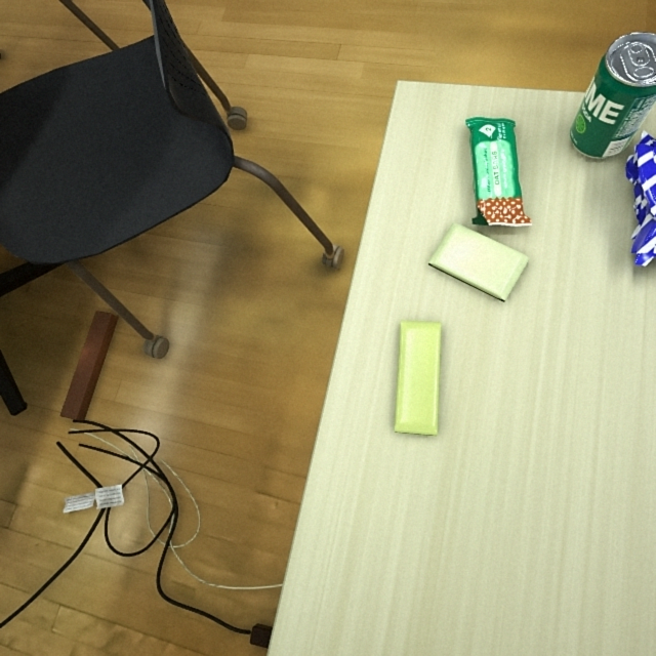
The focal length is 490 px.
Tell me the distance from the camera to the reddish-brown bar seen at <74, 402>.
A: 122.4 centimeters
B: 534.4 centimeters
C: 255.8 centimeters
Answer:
A
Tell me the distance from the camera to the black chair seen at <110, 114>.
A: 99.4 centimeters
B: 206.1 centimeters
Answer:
A
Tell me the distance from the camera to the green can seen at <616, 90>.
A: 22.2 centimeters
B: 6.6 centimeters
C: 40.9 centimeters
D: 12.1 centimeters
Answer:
C
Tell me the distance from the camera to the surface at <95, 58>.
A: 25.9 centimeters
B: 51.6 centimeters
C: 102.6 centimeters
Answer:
C
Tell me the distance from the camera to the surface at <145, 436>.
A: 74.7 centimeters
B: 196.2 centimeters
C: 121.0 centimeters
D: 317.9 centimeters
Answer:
C
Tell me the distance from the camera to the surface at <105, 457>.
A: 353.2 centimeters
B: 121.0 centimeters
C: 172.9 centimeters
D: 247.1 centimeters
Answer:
B
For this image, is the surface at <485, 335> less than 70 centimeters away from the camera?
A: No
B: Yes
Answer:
B
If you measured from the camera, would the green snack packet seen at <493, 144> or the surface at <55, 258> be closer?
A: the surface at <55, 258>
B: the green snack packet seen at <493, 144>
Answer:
B
